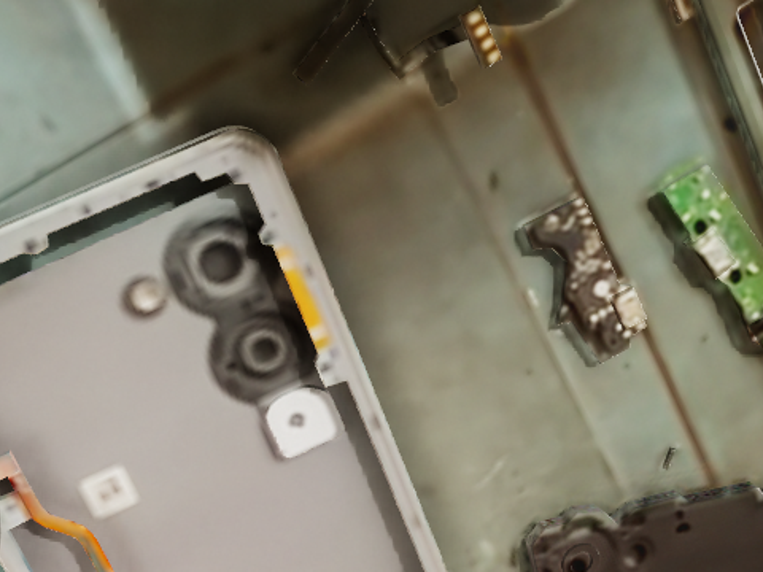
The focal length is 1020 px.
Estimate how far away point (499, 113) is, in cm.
19.3
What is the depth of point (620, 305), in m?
0.205
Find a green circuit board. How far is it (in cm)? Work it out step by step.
Location: (747, 280)
Opposite edges: (712, 278), (760, 244)
Size in pixels = √((760 - 712)² + (278 - 244)²) = 59 px
Physical size ≈ 1.3 cm
Distance from the camera = focal length · physical size / size in pixels = 1020 · 1.3 / 59 = 22.5 cm
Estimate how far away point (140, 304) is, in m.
0.184
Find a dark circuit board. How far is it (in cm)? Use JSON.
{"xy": [574, 234], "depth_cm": 20.0}
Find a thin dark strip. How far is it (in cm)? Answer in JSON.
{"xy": [356, 8], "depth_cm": 18.0}
